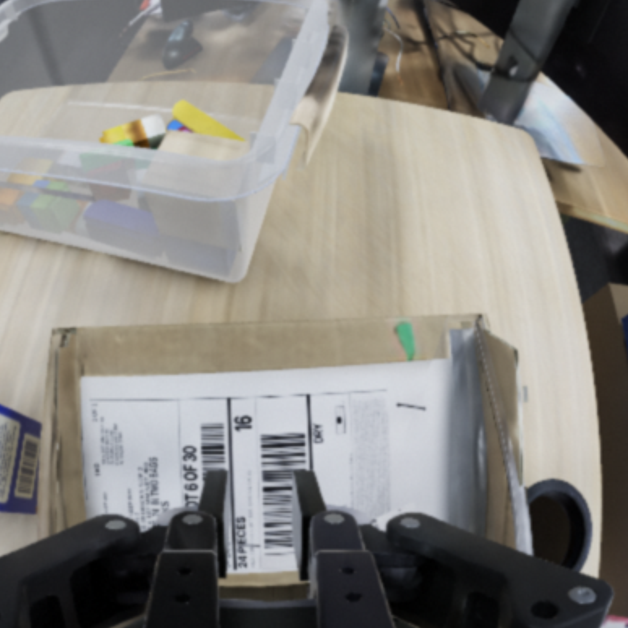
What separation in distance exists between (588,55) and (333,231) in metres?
0.551

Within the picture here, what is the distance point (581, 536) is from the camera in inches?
11.25

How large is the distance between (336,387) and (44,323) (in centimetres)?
24.5

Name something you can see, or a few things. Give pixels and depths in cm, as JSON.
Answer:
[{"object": "clear plastic bin", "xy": [12, 78], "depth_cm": 32.0}]

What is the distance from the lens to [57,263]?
328 mm

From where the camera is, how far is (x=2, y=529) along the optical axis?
0.764ft

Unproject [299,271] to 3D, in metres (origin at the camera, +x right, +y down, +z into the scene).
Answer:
(-0.012, -0.034, 0.351)

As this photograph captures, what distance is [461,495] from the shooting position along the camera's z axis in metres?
0.210

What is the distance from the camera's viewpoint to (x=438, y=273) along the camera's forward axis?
0.368 meters

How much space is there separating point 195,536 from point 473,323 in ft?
0.602

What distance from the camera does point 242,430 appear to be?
0.202 m

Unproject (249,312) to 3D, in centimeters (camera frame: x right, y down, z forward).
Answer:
(-4.9, -0.1, 33.1)

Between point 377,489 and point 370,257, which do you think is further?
point 370,257

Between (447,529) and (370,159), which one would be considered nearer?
(447,529)

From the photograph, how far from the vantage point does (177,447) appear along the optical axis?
0.196 metres

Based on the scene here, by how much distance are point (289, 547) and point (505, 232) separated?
0.343 metres

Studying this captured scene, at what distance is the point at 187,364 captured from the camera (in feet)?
0.669

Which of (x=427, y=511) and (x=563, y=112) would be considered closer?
(x=427, y=511)
